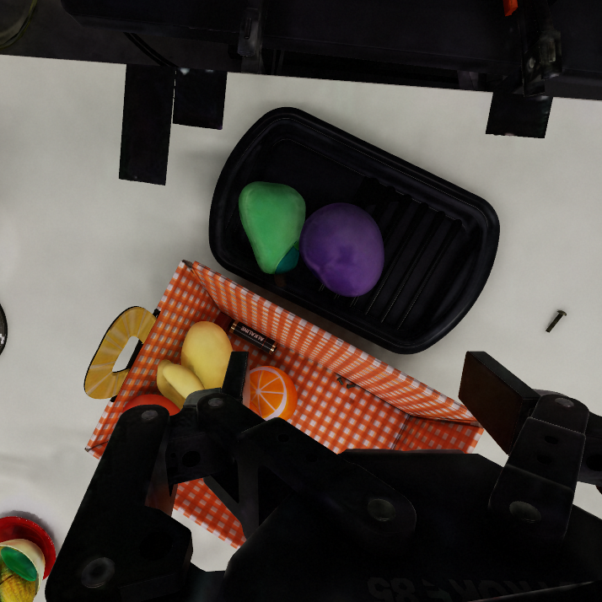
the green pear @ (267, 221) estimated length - 7.7 centimetres
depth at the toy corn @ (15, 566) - 46.2 centimetres
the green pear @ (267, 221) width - 4.8 centimetres
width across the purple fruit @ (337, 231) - 8.2 centimetres
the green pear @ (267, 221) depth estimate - 33.3 centimetres
